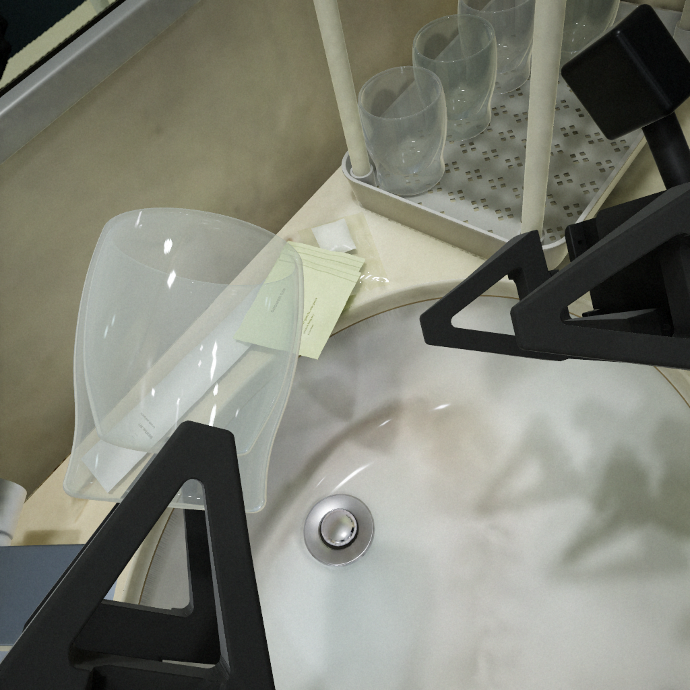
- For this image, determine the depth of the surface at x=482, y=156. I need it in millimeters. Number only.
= 560
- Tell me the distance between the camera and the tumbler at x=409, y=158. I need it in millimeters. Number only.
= 509
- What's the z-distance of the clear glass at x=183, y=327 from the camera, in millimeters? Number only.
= 173
